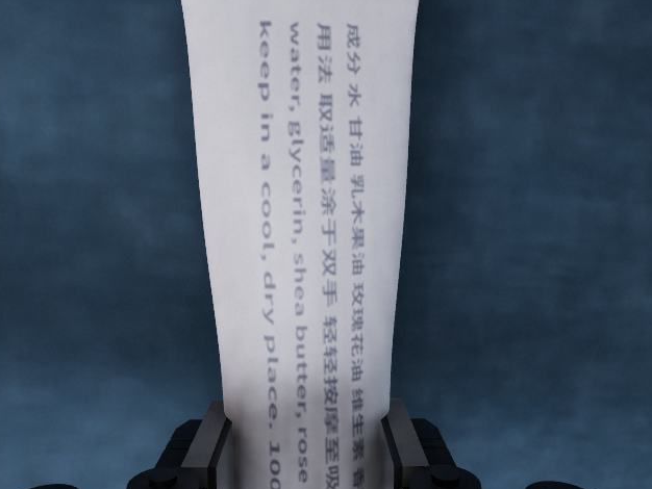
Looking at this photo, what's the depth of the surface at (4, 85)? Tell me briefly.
0.164 m.
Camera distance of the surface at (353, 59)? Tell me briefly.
The depth is 0.125 m.
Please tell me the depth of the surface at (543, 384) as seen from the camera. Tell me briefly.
It's about 0.186 m away.
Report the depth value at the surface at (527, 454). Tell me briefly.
0.192 m from the camera.
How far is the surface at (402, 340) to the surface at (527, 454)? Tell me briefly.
About 0.055 m apart.
